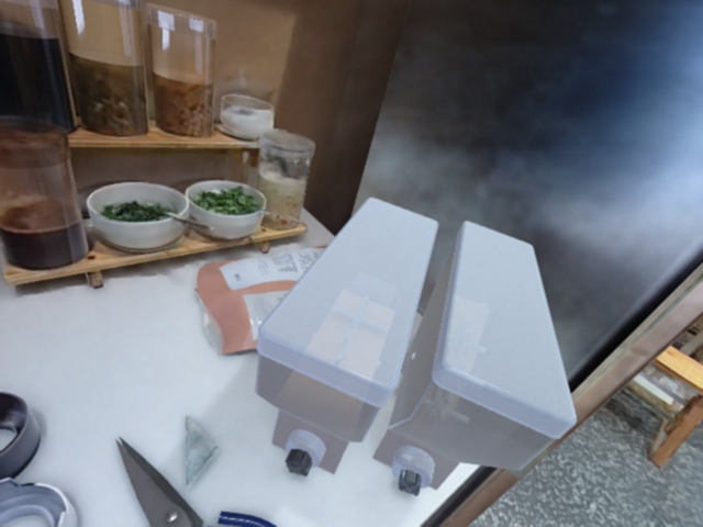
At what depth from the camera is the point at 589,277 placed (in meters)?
0.374

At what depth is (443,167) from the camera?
1.598 feet

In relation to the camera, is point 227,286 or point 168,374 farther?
point 227,286

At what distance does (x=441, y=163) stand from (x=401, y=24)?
418 mm

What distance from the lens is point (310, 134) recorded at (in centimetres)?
73.3

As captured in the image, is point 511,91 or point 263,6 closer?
point 511,91

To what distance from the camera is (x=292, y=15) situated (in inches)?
22.82

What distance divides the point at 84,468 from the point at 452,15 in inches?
24.34

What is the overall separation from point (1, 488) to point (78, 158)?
0.450m

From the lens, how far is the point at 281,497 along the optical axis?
1.003 feet

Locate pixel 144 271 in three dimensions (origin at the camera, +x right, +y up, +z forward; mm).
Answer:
(-296, -12, 491)

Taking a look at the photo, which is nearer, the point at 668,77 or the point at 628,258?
the point at 668,77

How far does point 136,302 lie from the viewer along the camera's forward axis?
0.443 meters

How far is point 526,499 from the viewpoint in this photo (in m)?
1.306

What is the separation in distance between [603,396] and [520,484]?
4.117 ft

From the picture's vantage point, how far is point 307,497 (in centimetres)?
31.1

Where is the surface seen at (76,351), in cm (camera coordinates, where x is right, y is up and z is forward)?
(-29.6, -9.5, 36.9)
